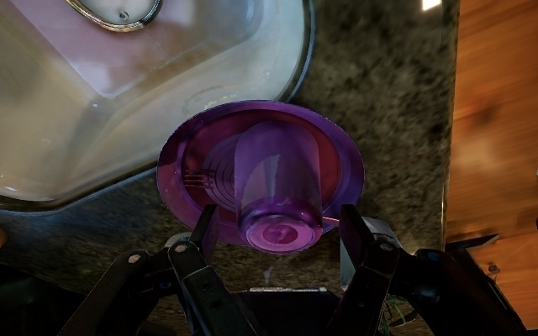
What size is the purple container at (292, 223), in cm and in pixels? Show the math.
Real size ≈ 10.1 cm
Opposite edges: (273, 120), (281, 254)
Apparent size = √((281 − 273)² + (254 − 120)²) = 134 px
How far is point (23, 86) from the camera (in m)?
0.33
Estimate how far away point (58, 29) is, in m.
0.34
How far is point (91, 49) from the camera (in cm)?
35.8
